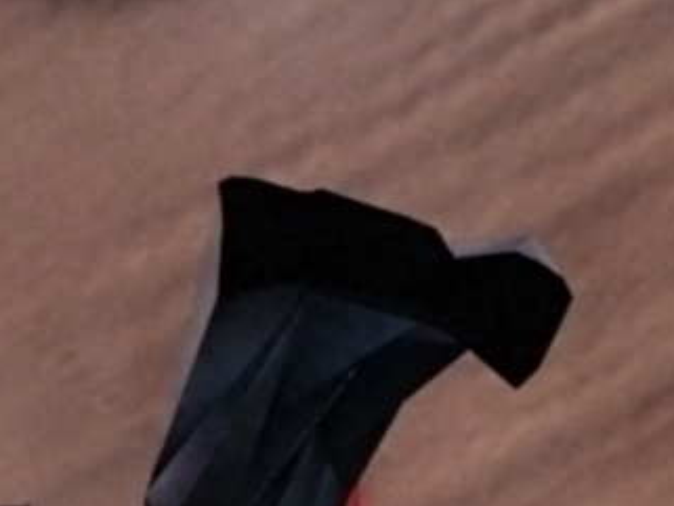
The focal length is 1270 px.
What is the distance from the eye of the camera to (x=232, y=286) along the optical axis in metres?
0.023

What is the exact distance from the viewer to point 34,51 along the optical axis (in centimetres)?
13.7

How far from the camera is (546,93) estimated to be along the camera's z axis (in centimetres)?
13.7

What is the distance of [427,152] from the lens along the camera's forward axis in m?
0.137

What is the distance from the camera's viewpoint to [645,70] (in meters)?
0.137

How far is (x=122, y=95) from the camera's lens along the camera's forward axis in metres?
0.137
